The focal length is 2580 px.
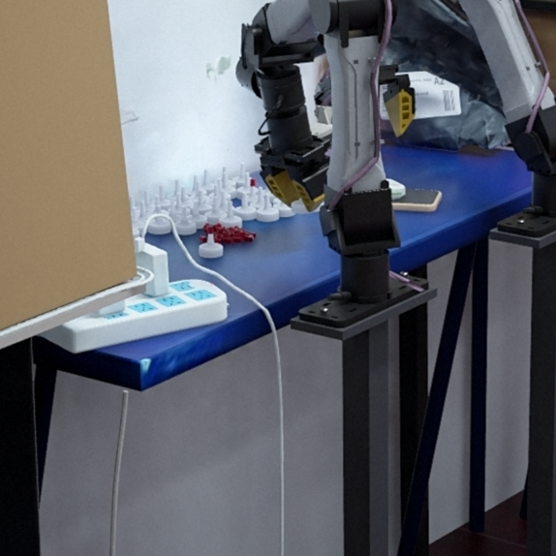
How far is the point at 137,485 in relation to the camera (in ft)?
12.395

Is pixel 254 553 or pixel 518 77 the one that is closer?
pixel 518 77

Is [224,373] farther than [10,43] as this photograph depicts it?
Yes

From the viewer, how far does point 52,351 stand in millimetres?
3157

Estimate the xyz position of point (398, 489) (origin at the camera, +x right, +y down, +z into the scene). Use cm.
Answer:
(20.3, 35.7, 435.6)

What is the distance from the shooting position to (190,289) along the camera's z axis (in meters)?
3.233

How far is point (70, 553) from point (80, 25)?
102.4cm

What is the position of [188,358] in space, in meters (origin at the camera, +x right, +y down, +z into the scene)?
(-0.109, 0.099, 3.150)

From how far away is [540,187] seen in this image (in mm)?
3576

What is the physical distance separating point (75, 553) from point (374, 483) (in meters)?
0.574

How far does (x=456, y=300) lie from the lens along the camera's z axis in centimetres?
407.4

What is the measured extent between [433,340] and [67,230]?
4.997ft

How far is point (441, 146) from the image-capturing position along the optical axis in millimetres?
3984

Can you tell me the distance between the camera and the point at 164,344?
313.5 centimetres

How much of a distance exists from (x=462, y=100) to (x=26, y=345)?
3.768 ft

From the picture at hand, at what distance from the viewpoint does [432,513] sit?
4458mm

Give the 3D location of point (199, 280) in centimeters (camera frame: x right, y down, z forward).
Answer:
(-10.0, 0.3, 326.5)

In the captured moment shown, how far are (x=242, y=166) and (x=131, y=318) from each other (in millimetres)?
694

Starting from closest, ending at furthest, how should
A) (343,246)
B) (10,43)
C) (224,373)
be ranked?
(10,43)
(343,246)
(224,373)

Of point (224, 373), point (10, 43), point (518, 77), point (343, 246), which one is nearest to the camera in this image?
point (10, 43)

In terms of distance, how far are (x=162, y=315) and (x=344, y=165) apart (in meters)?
0.294

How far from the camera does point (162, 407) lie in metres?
3.793

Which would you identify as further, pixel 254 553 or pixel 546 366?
pixel 254 553
